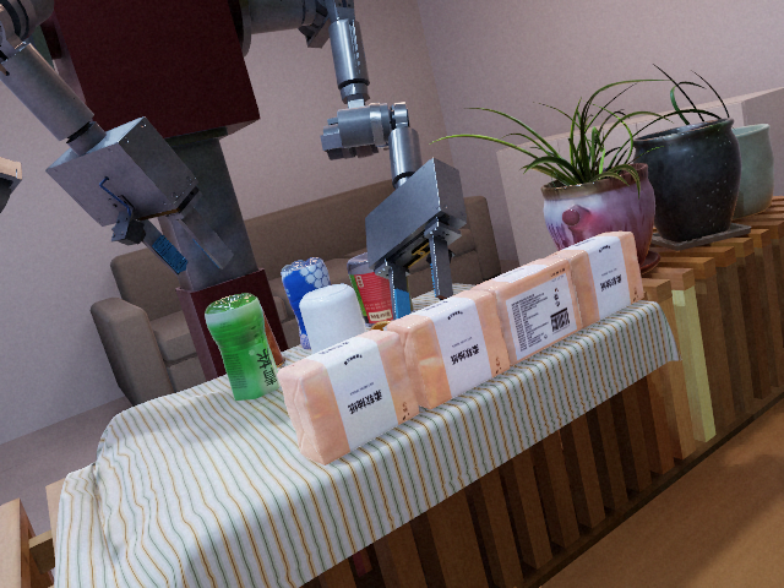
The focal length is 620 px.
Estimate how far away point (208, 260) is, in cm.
105.7
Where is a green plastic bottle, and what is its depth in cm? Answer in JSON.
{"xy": [228, 330], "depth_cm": 73.3}
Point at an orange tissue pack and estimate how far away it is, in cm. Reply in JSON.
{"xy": [332, 409], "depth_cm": 53.5}
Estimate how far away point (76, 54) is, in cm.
91.3
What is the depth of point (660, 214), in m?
1.034
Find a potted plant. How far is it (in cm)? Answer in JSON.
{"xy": [567, 197], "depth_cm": 91.9}
